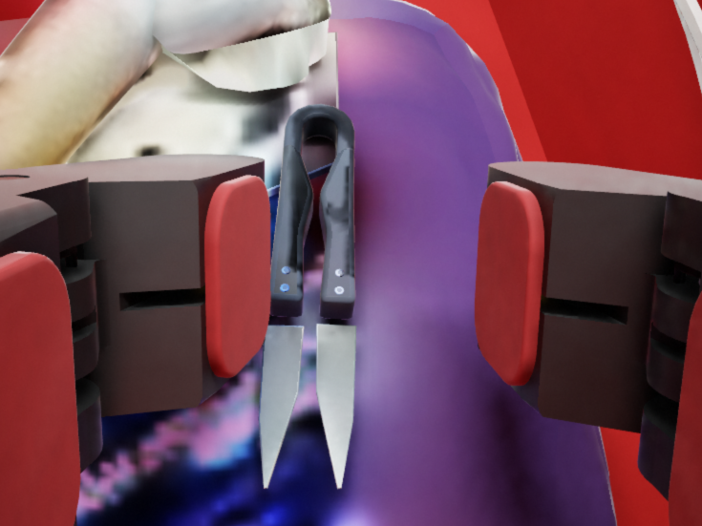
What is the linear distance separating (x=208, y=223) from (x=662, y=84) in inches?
5.80

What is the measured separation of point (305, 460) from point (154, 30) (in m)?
0.13

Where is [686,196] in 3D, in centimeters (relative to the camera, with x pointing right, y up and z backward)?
(4.4, 0.9, -10.1)

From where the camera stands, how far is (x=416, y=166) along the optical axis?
0.736ft

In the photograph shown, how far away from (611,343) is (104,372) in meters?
0.08

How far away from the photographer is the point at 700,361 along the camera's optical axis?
0.258 feet

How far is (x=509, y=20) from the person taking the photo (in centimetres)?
30.9

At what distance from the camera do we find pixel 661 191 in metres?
0.12

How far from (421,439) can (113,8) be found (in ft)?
0.47

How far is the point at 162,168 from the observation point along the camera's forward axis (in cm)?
13.7

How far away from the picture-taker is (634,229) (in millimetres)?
116

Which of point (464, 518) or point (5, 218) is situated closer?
point (5, 218)

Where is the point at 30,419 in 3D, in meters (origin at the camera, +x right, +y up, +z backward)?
(-0.031, -0.015, -0.075)

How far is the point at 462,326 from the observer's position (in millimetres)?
196

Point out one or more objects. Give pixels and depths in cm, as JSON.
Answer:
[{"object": "white cord", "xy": [690, 6], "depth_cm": 16.7}, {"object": "black thread snips", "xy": [334, 222], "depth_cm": 19.6}]

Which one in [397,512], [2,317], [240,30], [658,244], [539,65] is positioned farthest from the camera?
[539,65]

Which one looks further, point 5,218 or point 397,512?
point 397,512

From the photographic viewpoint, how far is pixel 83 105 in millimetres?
204
